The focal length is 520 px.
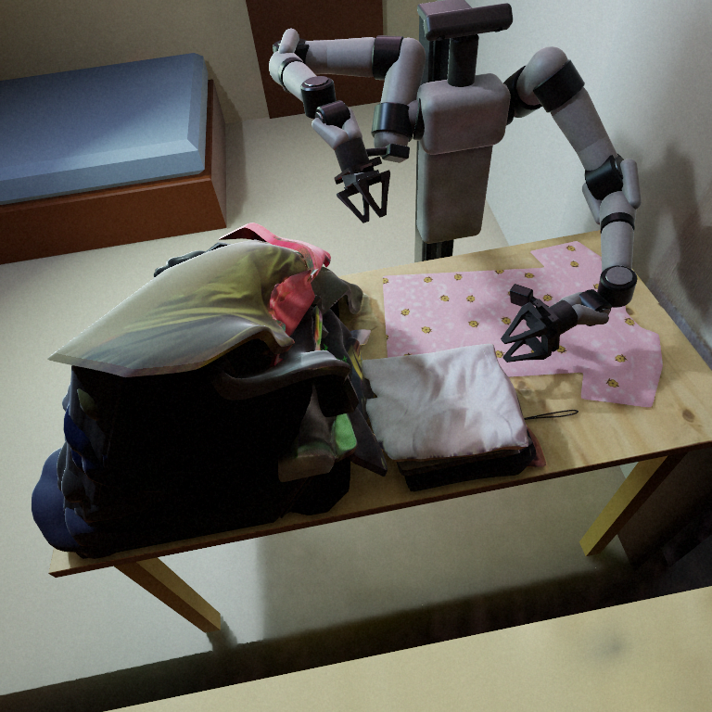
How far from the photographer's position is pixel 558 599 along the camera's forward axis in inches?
59.14

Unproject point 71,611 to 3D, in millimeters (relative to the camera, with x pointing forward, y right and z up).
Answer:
(1579, -869, -781)

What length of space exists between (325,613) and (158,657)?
49.3 cm

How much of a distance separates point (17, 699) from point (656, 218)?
2.193 m

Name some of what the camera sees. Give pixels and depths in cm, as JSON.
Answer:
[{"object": "olive garment", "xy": [231, 284], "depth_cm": 71.8}]

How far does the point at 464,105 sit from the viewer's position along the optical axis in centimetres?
111.6

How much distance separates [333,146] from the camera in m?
0.951

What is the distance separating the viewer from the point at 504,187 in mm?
2460

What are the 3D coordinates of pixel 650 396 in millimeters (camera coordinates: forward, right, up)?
(1038, 592, -81)

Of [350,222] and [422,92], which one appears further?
[350,222]

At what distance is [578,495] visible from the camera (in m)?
1.694

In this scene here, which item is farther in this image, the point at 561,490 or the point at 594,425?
the point at 561,490

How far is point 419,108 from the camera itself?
1.138m

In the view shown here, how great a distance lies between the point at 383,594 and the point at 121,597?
2.647 ft

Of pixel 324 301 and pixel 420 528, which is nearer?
pixel 324 301

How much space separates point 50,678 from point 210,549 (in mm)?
534

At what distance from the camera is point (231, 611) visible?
5.071 ft

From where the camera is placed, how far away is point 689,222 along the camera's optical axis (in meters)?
1.254
